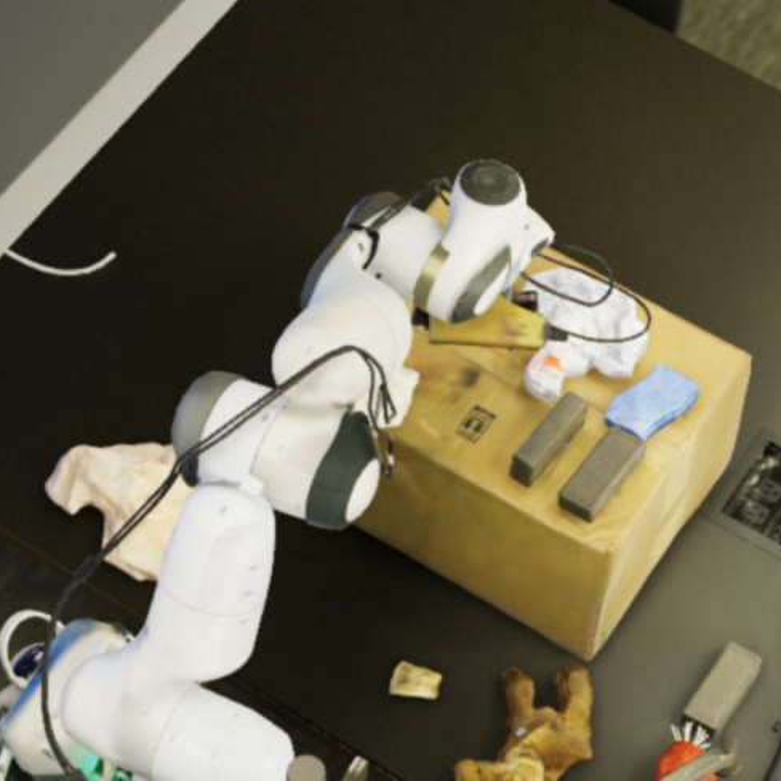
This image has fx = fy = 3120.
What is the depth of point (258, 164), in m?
4.365
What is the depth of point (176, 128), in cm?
439.5
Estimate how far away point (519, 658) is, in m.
3.930
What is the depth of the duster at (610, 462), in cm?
393.9
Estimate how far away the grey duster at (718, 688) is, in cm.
386.3
